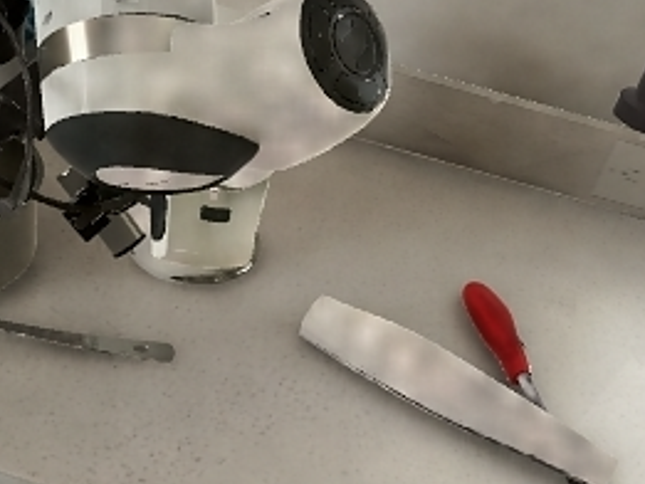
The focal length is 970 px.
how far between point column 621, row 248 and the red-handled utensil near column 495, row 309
263 millimetres
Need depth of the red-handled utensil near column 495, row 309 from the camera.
987 millimetres
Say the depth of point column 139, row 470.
765 millimetres
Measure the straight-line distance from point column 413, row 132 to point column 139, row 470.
610 millimetres
